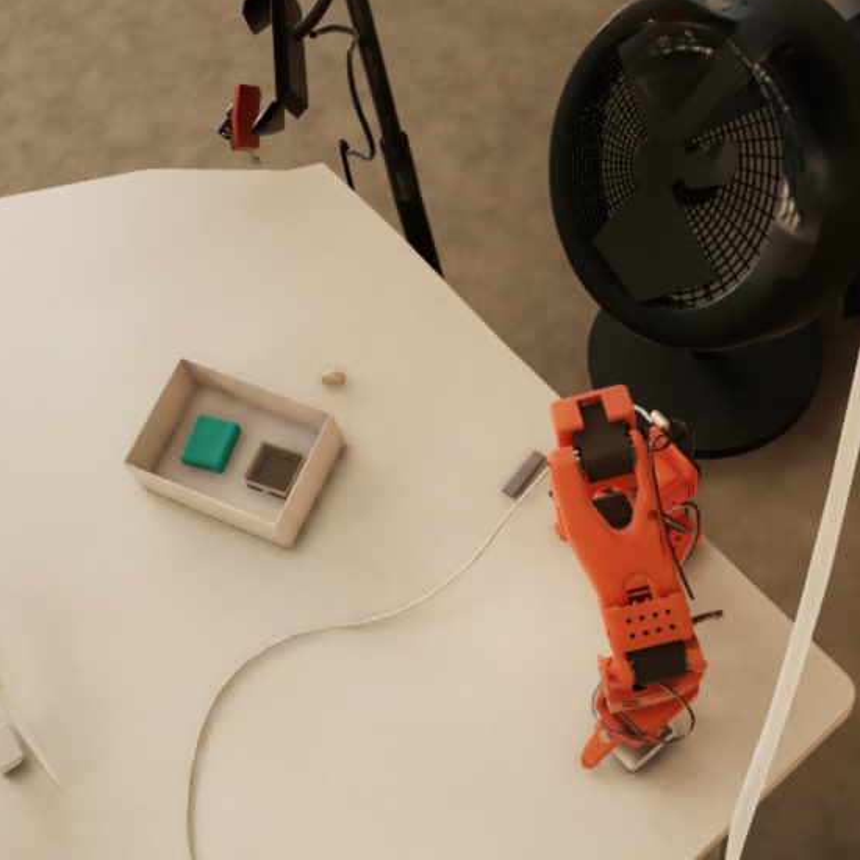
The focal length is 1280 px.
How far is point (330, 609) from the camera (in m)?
1.058
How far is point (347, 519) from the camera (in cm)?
109.4
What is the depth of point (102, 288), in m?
1.278
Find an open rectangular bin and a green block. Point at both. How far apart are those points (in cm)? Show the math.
Open rectangular bin: at (180, 416), depth: about 117.8 cm
Green block: at (216, 443), depth: about 113.9 cm
Difference in the image plane: about 4.4 cm
Depth difference = 117.8 - 113.9 = 3.9 cm
Distance = sqrt(difference in the image plane^2 + depth difference^2) = sqrt(4.4^2 + 3.9^2) = 5.9 cm
